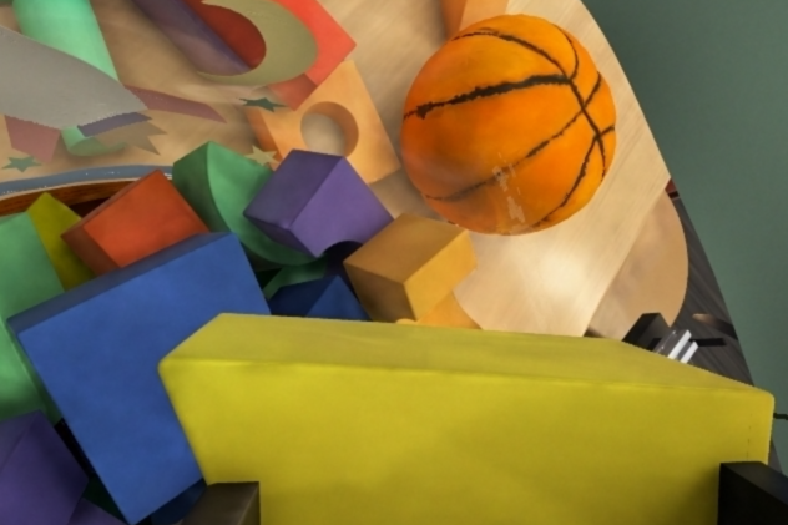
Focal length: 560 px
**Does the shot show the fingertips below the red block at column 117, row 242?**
Yes

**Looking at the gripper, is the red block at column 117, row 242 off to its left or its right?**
Left

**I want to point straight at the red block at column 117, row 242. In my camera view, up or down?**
Up

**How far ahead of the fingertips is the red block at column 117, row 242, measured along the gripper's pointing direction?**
12 cm

